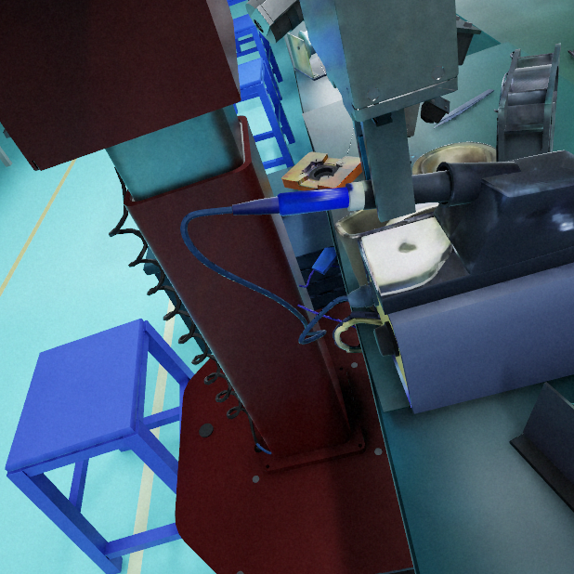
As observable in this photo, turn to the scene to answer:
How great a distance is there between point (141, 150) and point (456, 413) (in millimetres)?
354

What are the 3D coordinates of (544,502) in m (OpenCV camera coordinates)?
(0.165, 0.138, 0.324)

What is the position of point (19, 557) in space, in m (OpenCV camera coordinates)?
(-0.667, 0.675, 1.187)

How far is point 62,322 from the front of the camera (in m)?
1.846

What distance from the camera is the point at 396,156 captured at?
0.278 metres

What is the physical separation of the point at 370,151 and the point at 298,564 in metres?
0.639

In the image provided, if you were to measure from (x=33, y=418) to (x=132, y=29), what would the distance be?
0.813m

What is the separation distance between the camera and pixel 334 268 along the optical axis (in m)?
1.017

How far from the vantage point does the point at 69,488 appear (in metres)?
1.295

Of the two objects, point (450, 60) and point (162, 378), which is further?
point (162, 378)

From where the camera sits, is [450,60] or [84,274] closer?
[450,60]

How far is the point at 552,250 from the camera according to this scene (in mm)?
319

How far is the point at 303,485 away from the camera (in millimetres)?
784

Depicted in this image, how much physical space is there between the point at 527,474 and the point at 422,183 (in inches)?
8.19

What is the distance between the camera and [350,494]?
755 millimetres

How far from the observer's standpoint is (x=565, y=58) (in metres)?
0.729

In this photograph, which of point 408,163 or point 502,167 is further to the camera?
point 502,167
